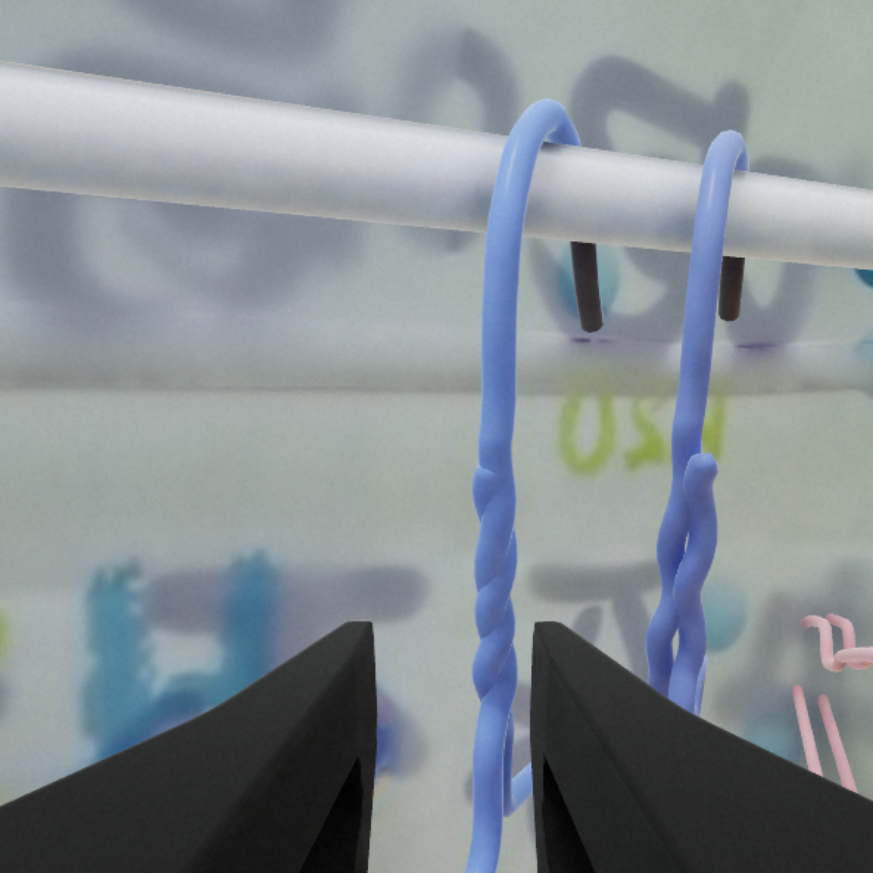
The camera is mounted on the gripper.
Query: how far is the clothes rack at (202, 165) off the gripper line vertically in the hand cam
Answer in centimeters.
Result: 4.9 centimetres up
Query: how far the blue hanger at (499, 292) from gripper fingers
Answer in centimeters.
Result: 4.3 centimetres
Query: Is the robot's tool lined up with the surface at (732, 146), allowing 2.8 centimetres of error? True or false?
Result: false
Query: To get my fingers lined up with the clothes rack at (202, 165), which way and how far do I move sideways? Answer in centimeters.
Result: 2.7 centimetres left
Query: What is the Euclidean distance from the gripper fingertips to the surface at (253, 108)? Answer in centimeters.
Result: 6.6 centimetres
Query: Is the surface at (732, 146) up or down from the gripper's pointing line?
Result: up
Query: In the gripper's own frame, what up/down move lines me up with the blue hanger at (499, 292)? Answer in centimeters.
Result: 3.5 centimetres up
